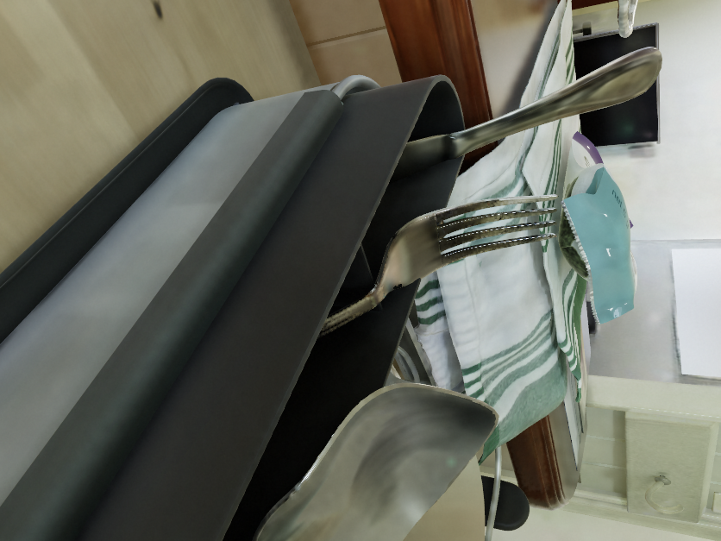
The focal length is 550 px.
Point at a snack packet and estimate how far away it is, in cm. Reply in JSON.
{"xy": [602, 200], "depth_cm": 32.4}
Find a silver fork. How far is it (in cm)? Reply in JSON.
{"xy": [412, 246], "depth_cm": 19.3}
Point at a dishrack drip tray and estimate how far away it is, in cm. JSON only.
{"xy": [105, 205], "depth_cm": 20.1}
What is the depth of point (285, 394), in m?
0.12
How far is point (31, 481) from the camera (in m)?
0.11
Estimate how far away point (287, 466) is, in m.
0.16
